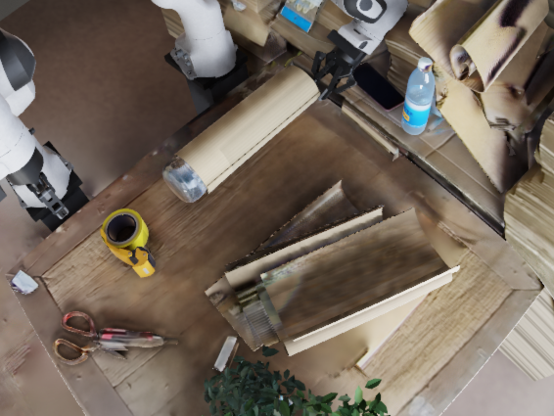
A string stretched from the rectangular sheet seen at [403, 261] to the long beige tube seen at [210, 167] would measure 49.2 centimeters.
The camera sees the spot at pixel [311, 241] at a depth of 110.8 centimeters.
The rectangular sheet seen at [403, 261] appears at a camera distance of 109.9 centimeters.
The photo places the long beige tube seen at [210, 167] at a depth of 115.7 centimeters.
